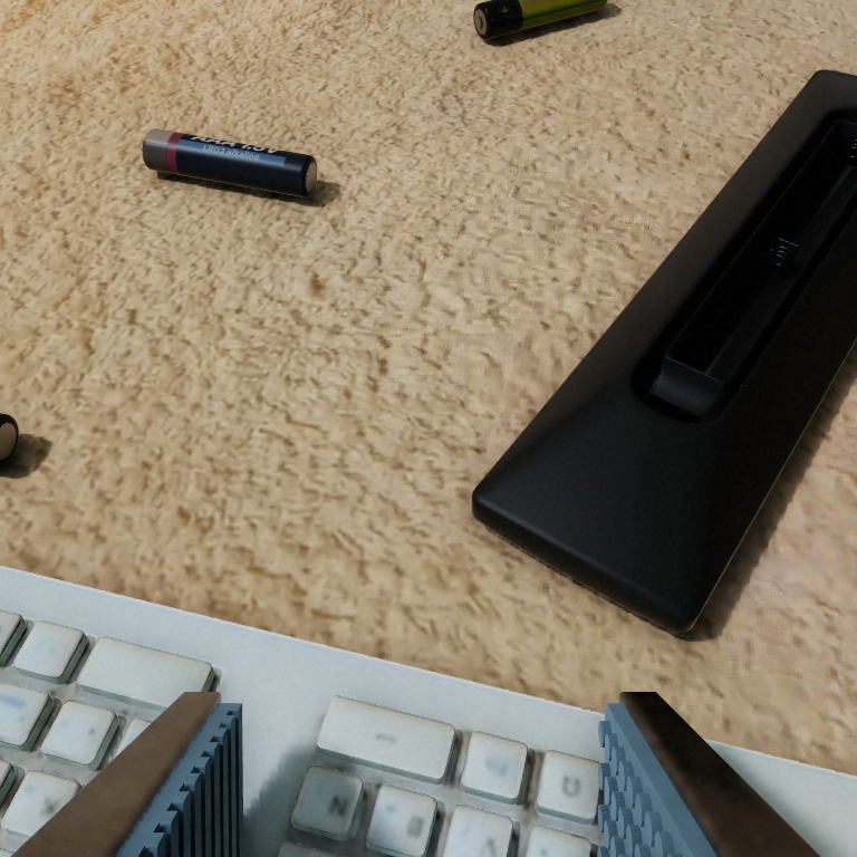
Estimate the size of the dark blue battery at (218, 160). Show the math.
True size: about 4.4 cm
Endpoints: (142, 146), (316, 178)
Apparent size = sqrt((316 - 142)^2 + (178 - 146)^2) = 177 px
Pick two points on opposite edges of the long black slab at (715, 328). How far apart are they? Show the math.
True size: about 4.3 cm
Endpoints: (642, 286), (826, 391)
Apparent size = sqrt((826 - 642)^2 + (391 - 286)^2) = 212 px
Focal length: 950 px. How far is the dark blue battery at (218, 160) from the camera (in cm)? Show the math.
Depth = focal length * true size / apparent size = 950 * 4.4 / 177 = 23.6 cm
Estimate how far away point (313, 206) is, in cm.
23.5
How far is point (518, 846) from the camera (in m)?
0.124
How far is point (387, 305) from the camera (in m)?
0.213
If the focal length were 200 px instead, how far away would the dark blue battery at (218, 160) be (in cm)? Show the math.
Depth = focal length * true size / apparent size = 200 * 4.4 / 177 = 5.0 cm
